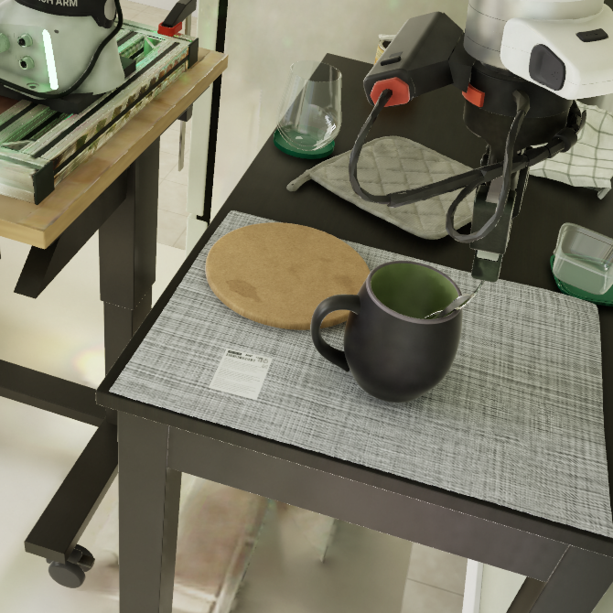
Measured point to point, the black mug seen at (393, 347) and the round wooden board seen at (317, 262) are 0.23 m apart.
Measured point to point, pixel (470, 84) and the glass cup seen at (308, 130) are 0.51 m apart.
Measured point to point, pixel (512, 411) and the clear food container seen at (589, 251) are 0.31 m apart.
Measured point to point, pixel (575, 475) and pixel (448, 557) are 0.86 m apart.
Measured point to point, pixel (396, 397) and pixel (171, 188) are 1.76 m apart.
